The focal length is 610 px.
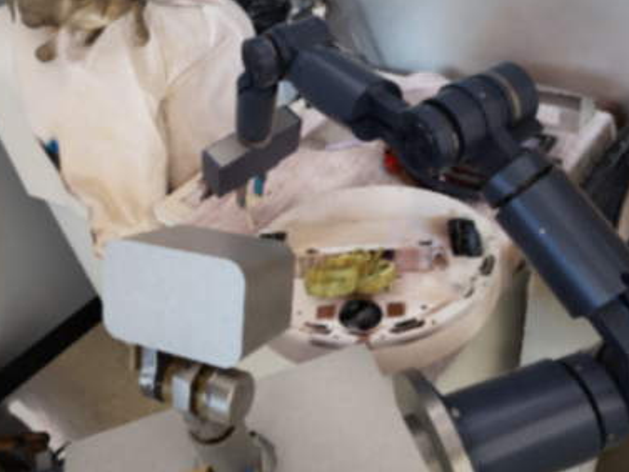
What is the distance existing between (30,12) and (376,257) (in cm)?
79.0

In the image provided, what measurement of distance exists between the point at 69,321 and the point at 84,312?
2.28 inches

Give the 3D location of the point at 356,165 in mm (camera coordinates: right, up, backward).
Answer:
(75, 127, -1100)

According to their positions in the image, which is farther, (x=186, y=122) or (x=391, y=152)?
(x=186, y=122)

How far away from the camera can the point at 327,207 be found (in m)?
0.943

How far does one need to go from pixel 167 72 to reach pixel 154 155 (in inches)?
6.43

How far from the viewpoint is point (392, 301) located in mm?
737

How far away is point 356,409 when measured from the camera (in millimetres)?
527

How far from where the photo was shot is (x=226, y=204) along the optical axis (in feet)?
3.565

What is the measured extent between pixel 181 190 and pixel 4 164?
855mm

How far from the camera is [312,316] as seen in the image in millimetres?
738

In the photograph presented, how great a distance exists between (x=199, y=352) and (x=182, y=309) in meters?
0.029

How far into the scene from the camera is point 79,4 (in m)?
1.115

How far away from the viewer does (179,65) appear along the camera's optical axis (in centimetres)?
115.6

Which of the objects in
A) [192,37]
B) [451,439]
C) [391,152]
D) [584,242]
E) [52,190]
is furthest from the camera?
[52,190]

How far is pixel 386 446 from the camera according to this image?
0.497 m

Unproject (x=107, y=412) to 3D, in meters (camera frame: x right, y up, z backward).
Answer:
(-0.640, -0.547, -1.858)

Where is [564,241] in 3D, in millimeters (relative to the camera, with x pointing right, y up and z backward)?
(229, -5, -561)

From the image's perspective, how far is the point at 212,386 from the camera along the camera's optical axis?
40.2 cm

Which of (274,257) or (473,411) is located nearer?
(274,257)

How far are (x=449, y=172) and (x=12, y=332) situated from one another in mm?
1549

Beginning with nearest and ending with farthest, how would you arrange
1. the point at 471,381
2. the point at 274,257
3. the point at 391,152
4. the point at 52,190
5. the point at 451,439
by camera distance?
the point at 274,257, the point at 451,439, the point at 471,381, the point at 391,152, the point at 52,190

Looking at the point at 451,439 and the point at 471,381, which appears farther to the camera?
the point at 471,381
